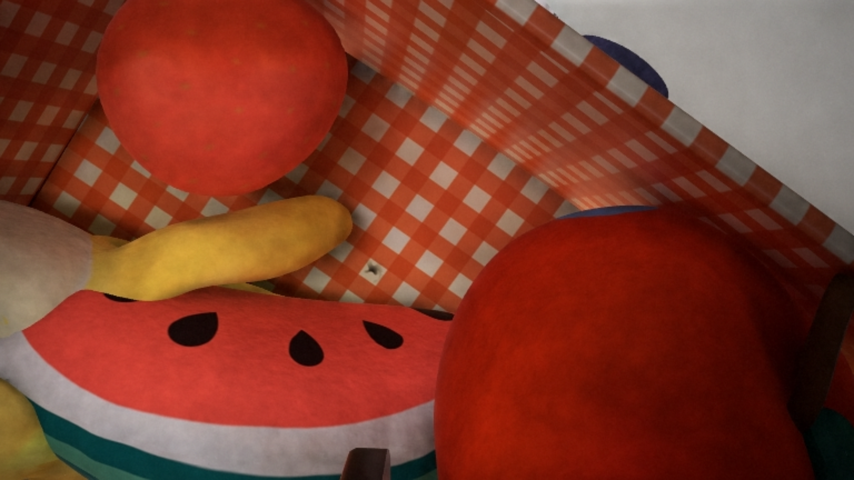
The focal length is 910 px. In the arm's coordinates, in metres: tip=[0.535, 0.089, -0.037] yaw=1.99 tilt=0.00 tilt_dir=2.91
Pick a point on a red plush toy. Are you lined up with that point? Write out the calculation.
Red plush toy: at (186, 65)
Where the gripper would land: (591, 396)
Error right in the picture ≈ -0.084 m
Error up in the picture ≈ 0.074 m
Picture right, in the arm's axes = (cos(yaw), sin(yaw)) = (cos(1.99), sin(1.99)) = (-0.407, 0.913)
Picture up, in the arm's axes = (-sin(yaw), cos(yaw)) = (-0.913, -0.407)
Move = error right · picture right + error up · picture up = -0.084 · (-0.407, 0.913) + 0.074 · (-0.913, -0.407) = (-0.033, -0.107) m
New position = tip + move = (0.535, 0.089) + (-0.033, -0.107) = (0.502, -0.018) m
Distance to move = √((-0.033)² + (-0.107)²) = 0.112 m
Lined up (within 0.02 m)? 0.112 ≥ 0.02, so no
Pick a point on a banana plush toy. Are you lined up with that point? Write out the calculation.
Banana plush toy: at (69, 260)
Where the gripper would land: (591, 396)
Error right in the picture ≈ -0.115 m
Error up in the picture ≈ 0.032 m
Picture right, in the arm's axes = (cos(yaw), sin(yaw)) = (cos(1.99), sin(1.99)) = (-0.407, 0.913)
Picture up, in the arm's axes = (-sin(yaw), cos(yaw)) = (-0.913, -0.407)
Move = error right · picture right + error up · picture up = -0.115 · (-0.407, 0.913) + 0.032 · (-0.913, -0.407) = (0.018, -0.118) m
New position = tip + move = (0.535, 0.089) + (0.018, -0.118) = (0.553, -0.029) m
Distance to move = √(0.018² + (-0.118)²) = 0.119 m
Lined up (within 0.02 m)? 0.119 ≥ 0.02, so no
